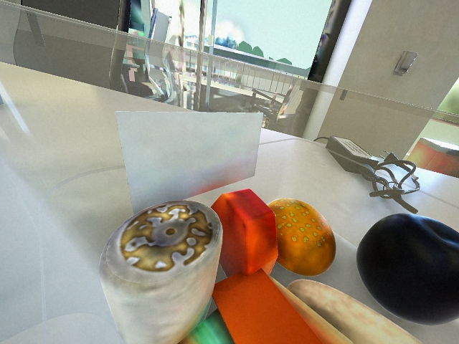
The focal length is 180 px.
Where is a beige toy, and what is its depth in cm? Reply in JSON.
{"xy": [317, 326], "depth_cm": 7.2}
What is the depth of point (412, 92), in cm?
123.5
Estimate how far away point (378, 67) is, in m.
1.195
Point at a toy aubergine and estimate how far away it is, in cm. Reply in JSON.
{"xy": [417, 271], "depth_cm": 8.9}
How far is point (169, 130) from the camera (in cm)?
8.7
